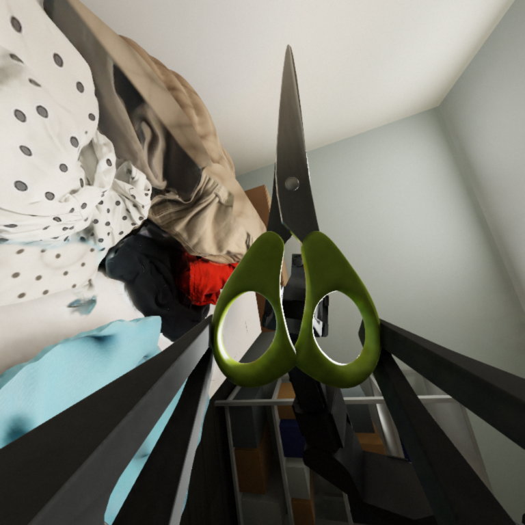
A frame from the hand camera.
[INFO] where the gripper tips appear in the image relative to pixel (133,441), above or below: Above.
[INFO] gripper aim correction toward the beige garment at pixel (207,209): 0.096 metres to the left, 0.031 metres up.
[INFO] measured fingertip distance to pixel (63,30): 0.267 metres.
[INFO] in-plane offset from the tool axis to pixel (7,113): 0.154 metres to the left, 0.100 metres up.
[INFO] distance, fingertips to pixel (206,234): 0.223 metres.
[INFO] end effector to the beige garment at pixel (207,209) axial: 0.200 metres.
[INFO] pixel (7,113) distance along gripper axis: 0.053 metres.
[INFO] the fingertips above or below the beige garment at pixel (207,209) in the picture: Below.
